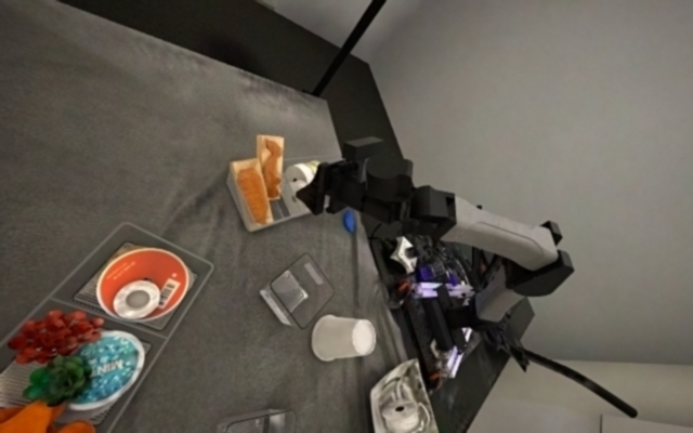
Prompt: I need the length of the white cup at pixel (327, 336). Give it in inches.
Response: 5

